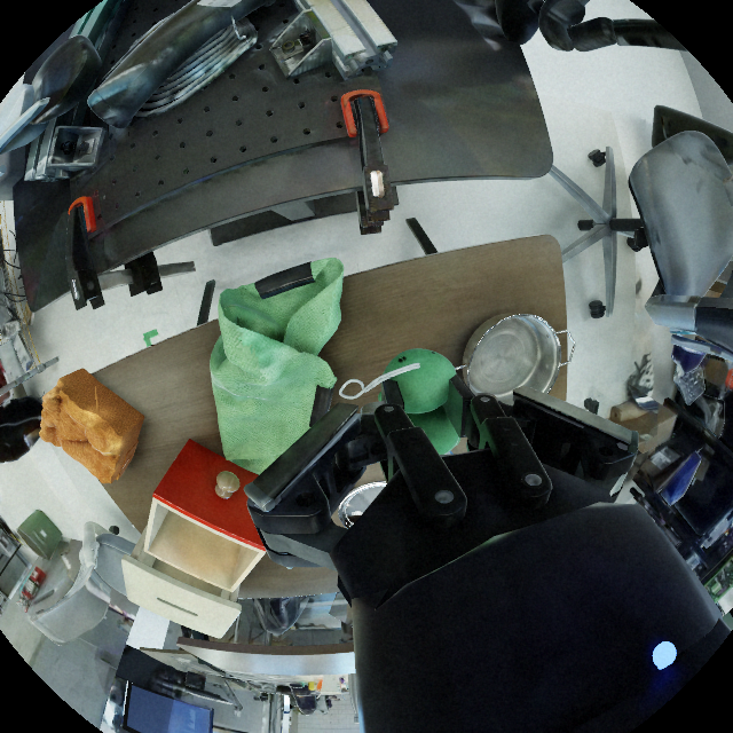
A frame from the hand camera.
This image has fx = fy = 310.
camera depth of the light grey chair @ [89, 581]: 65.0 centimeters
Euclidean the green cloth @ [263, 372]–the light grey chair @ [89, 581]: 138.5 centimeters
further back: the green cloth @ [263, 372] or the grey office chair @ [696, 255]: the grey office chair
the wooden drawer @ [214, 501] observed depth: 24.5 centimeters
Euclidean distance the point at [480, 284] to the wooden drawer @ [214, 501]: 30.9 centimeters
